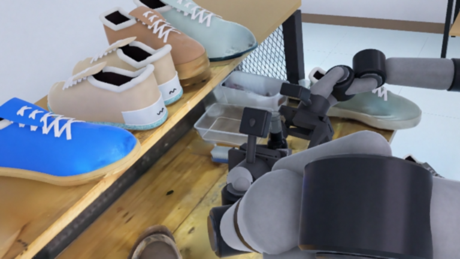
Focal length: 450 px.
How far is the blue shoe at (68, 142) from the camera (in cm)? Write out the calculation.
Actual span ≈ 9.7 cm
Edge pixels: (61, 185), (72, 118)
Span in pixels = √((72 - 61)² + (185 - 118)²) = 68 px
Distance from the camera = focal length · actual span / span in pixels = 450 · 9.7 / 68 = 64.2 cm
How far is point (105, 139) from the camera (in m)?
0.62
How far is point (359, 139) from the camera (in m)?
0.32
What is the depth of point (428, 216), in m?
0.28
